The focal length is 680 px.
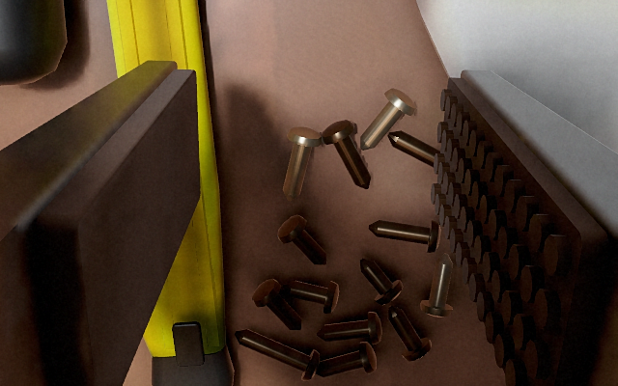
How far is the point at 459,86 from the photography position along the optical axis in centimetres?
9.2

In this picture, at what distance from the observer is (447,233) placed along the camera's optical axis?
0.295ft

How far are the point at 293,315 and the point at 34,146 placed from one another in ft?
0.284

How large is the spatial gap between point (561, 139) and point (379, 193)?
0.070 m

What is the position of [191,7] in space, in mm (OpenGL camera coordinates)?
(-21, 33, -119)

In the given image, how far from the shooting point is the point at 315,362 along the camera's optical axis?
0.140 m

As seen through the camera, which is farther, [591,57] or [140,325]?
[591,57]

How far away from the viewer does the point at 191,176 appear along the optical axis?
0.315 ft

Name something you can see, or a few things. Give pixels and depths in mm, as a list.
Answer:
- screw (305, 289): 137 mm

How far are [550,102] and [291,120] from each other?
0.156ft

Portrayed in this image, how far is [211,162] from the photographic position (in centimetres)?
12.8

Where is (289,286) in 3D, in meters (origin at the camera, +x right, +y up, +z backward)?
(-0.004, -0.019, -0.138)

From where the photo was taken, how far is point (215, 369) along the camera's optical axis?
137mm

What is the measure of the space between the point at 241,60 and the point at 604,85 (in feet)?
0.215

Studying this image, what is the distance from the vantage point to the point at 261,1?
0.412 feet

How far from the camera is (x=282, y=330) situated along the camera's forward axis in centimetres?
14.4

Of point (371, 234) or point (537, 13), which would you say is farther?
point (371, 234)

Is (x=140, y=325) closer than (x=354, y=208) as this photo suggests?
Yes
